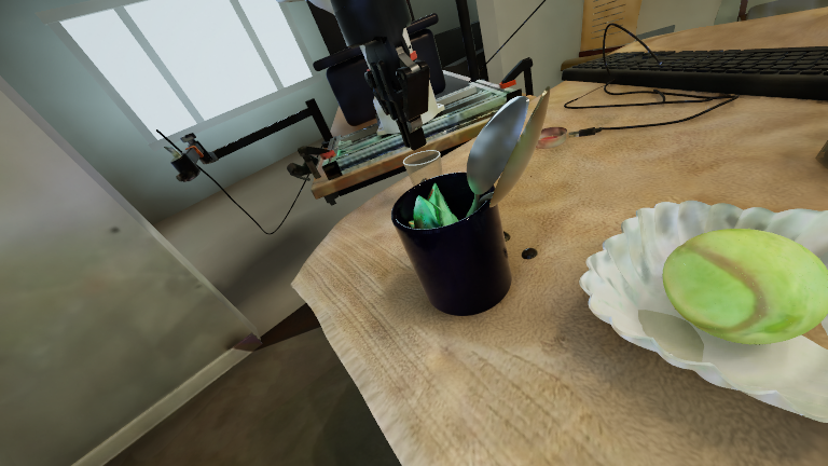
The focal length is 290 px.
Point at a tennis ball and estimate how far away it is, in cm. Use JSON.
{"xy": [761, 305], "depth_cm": 14.0}
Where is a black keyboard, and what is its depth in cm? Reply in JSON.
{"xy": [705, 68], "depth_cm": 41.7}
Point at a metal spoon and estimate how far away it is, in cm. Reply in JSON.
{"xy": [496, 155], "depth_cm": 12.8}
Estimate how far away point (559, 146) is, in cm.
42.6
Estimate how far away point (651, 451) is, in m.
0.147
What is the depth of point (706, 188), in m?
0.270
